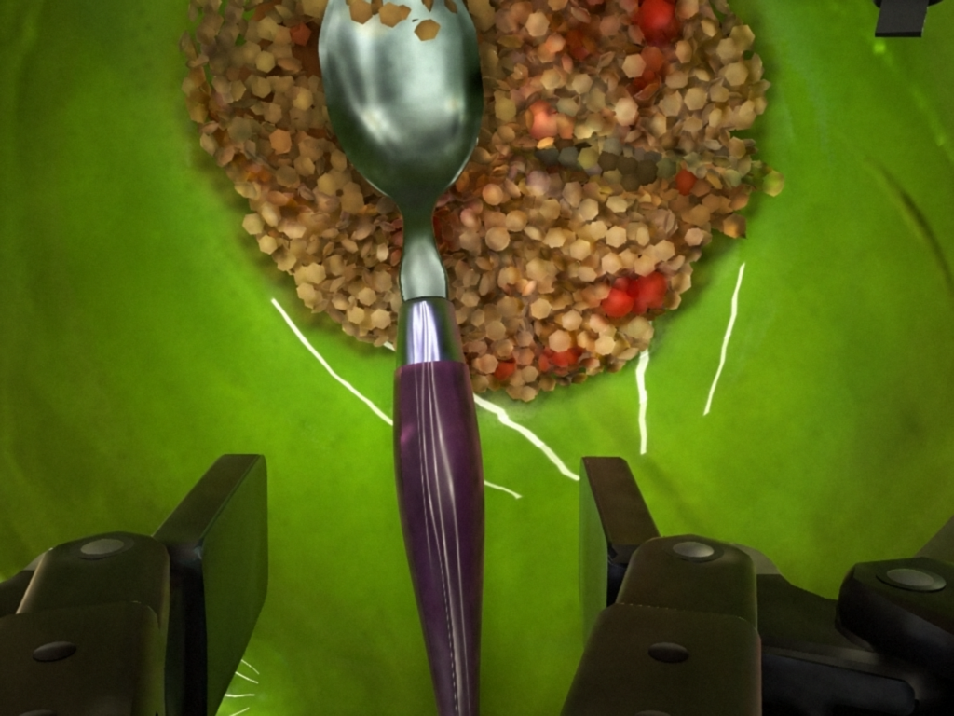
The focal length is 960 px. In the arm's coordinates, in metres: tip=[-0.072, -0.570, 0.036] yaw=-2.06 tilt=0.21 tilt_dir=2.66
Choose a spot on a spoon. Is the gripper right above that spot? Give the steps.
Spoon: pixel (412, 138)
Spot straight below the gripper: (432, 435)
Error right in the image ≈ -0.005 m
Error up in the image ≈ 0.044 m
Image right, in the arm's axes = (cos(yaw), sin(yaw)) = (cos(-2.06), sin(-2.06)) = (-0.470, -0.883)
Image up, in the arm's axes = (-sin(yaw), cos(yaw)) = (0.883, -0.470)
Move = error right · image right + error up · image up = -0.005 · (-0.470, -0.883) + 0.044 · (0.883, -0.470) = (0.041, -0.016) m
Target = tip + move = (-0.072, -0.570) + (0.041, -0.016) = (-0.031, -0.586) m
Distance to move = √(0.041² + (-0.016)²) = 0.044 m
Lined up (within 0.02 m)? 0.044 ≥ 0.02, so no
